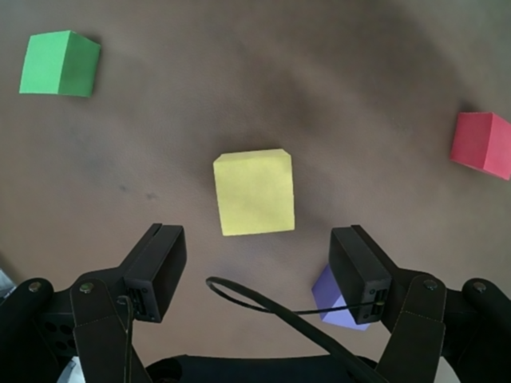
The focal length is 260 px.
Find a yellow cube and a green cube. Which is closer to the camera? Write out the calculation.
Yellow cube: pixel (251, 191), depth ≈ 20.2 cm
Green cube: pixel (60, 73), depth ≈ 17.3 cm
Compare the depths: 17.3 < 20.2
Closer: green cube
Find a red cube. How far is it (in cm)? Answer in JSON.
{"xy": [477, 137], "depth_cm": 20.5}
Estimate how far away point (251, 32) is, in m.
0.222
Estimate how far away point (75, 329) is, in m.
0.042
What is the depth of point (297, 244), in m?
0.279
